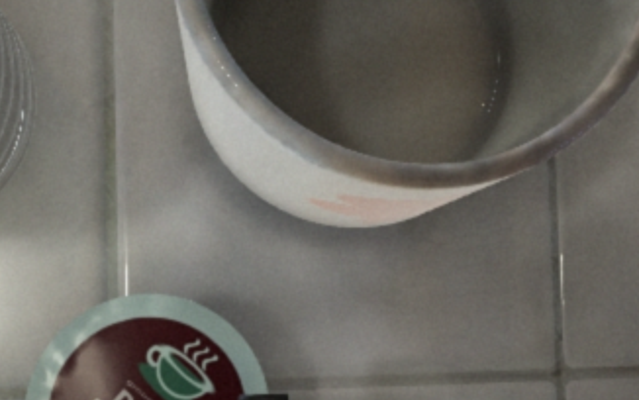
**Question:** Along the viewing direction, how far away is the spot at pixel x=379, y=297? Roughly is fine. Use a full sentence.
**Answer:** Measured from the camera, the spot at pixel x=379, y=297 is 0.27 m away.

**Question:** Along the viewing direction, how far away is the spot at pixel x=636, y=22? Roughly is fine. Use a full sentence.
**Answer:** Measured from the camera, the spot at pixel x=636, y=22 is 0.17 m away.

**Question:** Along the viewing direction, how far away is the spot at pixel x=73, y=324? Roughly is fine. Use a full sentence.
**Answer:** Measured from the camera, the spot at pixel x=73, y=324 is 0.21 m away.

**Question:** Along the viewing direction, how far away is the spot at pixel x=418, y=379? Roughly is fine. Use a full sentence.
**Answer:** Measured from the camera, the spot at pixel x=418, y=379 is 0.26 m away.

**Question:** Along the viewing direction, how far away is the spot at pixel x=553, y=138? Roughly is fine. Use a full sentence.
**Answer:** Measured from the camera, the spot at pixel x=553, y=138 is 0.17 m away.

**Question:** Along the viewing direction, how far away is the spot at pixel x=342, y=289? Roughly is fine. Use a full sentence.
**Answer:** Measured from the camera, the spot at pixel x=342, y=289 is 0.26 m away.

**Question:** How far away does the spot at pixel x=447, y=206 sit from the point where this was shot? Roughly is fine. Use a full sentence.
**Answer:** The z-distance from the camera to the spot at pixel x=447, y=206 is 0.27 m.

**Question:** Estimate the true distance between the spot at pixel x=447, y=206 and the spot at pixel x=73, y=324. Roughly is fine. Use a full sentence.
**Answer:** The spot at pixel x=73, y=324 lies at a distance from the spot at pixel x=447, y=206 of about 0.10 m.

